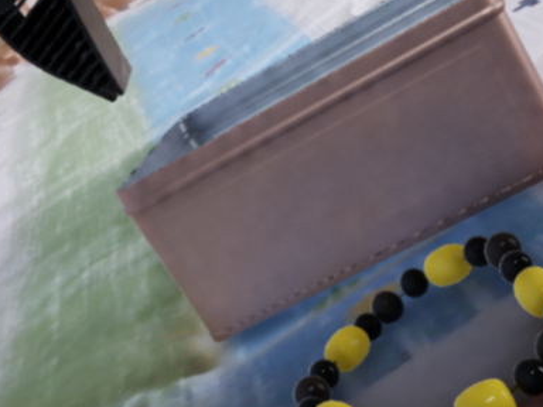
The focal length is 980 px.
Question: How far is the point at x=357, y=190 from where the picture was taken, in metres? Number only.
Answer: 0.330

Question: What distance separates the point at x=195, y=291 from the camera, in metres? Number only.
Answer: 0.352

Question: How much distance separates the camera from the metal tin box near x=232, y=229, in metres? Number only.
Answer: 0.342

